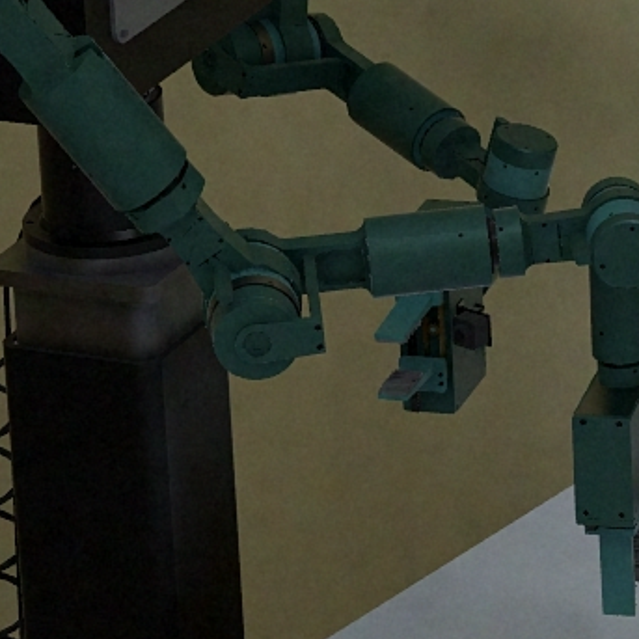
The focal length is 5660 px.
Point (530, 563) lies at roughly 4.60 m from the camera.
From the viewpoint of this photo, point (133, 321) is 4.43 m away.
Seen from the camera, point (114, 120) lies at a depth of 3.98 m.
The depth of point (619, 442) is 4.15 m.
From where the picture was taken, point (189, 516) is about 4.52 m away.
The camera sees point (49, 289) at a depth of 4.43 m.
